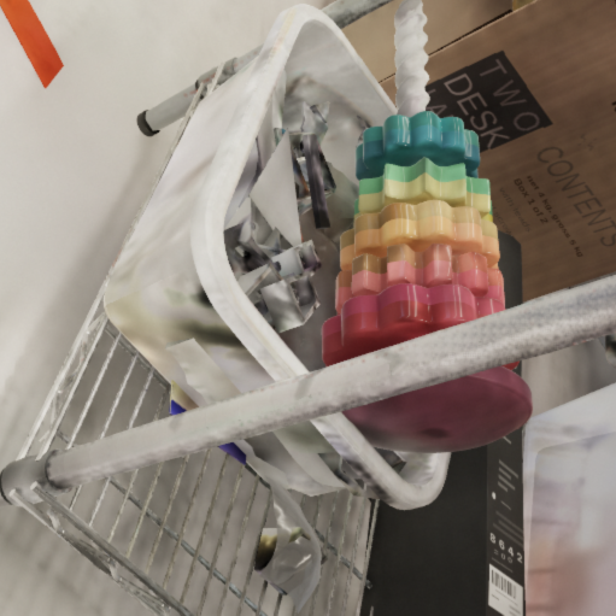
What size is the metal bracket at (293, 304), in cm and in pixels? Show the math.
Physical size ≈ 3.3 cm
Endpoints: (284, 279), (300, 325)
Size in the image = √((300 − 284)² + (325 − 279)²) = 49 px
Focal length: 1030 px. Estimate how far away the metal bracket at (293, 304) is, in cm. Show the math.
Distance from the camera = focal length × physical size ÷ size in the image = 1030 × 3.3 ÷ 49 = 69.4 cm
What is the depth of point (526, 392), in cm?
71.2
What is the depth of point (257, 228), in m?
0.763
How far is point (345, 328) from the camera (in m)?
0.738
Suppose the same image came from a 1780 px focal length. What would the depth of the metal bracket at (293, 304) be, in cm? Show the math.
Distance from the camera = focal length × physical size ÷ size in the image = 1780 × 3.3 ÷ 49 = 119.9 cm
